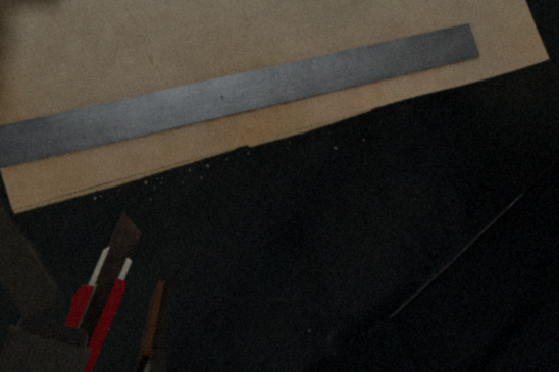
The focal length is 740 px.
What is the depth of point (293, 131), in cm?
51.3
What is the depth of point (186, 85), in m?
0.498
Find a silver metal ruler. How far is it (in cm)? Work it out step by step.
Position in the image: (216, 104)
Endpoints: (155, 91), (164, 130)
Size in the image = sqrt((164 - 155)^2 + (130 - 91)^2) = 40 px
Physical size ≈ 2.7 cm
Depth = focal length * physical size / size in the image = 740 * 2.7 / 40 = 50.0 cm
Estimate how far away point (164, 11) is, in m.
0.503
